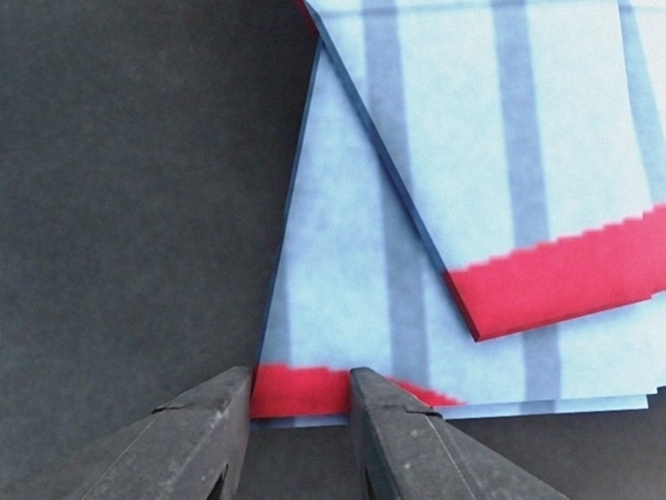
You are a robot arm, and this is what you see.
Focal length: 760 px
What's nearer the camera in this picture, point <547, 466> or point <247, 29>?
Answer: point <547, 466>
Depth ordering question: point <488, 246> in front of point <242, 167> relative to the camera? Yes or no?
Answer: yes
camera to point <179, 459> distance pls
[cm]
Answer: 9.8 cm
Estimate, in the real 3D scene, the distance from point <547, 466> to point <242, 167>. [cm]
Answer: 10.6 cm
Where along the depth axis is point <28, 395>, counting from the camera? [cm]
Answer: 19.2 cm
